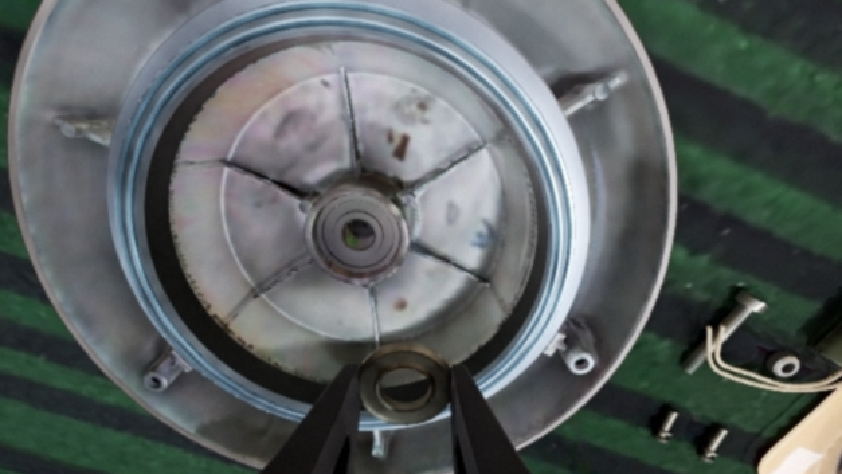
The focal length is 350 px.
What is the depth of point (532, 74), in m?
0.10
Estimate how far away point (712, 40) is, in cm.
12.7
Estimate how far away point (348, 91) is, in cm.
12.5
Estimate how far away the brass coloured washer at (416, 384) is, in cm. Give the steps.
True size ≈ 2.3 cm
Endpoints: (358, 384), (450, 384)
Size in the image = 450 - 358 = 92 px
Distance = focal length · true size / size in the image = 350 · 2.3 / 92 = 8.7 cm
